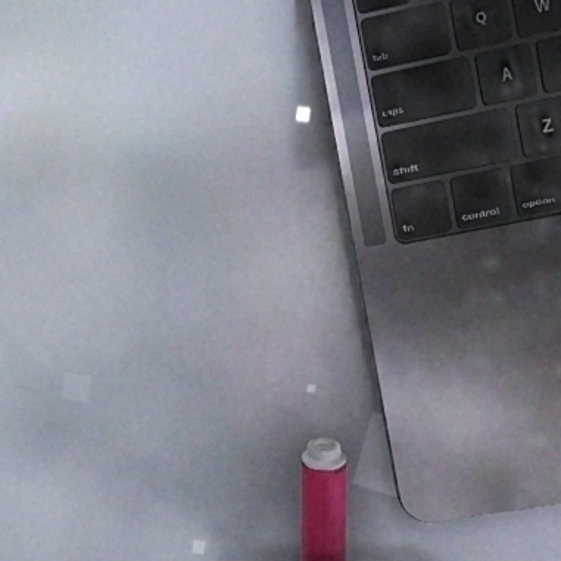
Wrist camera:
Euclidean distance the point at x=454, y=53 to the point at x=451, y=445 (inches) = 5
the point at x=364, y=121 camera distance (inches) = 4
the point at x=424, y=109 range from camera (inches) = 4
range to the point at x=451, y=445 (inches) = 4
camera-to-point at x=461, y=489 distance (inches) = 4
